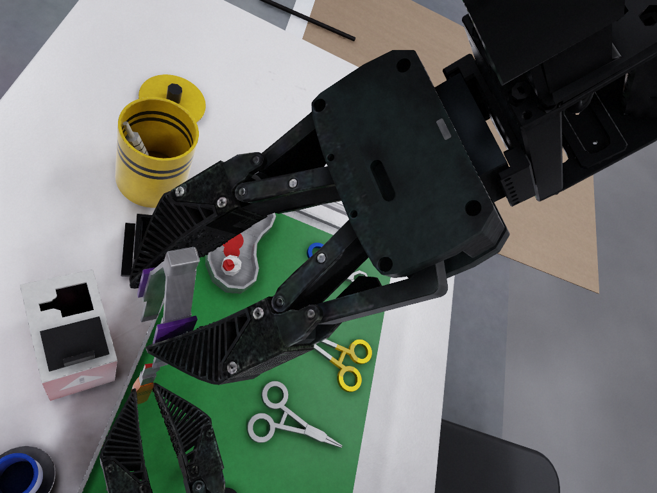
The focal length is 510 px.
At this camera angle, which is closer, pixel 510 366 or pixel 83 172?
pixel 83 172

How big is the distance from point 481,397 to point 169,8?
54.81 inches

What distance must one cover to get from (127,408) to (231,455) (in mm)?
150

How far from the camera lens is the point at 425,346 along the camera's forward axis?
688mm

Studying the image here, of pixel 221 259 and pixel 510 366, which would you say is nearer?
pixel 221 259

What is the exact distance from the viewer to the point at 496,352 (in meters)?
1.712

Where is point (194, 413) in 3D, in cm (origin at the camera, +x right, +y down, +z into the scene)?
(-9.7, 12.0, 36.8)

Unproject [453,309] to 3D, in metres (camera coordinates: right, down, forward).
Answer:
(0.424, 0.213, 1.723)

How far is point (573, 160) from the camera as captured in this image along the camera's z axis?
22.7 cm

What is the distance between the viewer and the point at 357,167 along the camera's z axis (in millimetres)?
189

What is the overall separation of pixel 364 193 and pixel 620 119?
0.408 feet

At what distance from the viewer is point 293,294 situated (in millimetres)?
208

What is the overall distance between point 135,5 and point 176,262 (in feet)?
2.288

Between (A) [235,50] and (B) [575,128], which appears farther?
(A) [235,50]

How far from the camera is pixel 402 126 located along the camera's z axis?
18.4 cm

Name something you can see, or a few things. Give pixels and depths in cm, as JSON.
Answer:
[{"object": "needle holder", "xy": [339, 379], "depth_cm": 54.0}, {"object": "artery clamp", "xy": [311, 429], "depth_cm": 50.5}]

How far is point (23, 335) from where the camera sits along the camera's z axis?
0.514 meters

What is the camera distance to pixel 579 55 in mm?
124
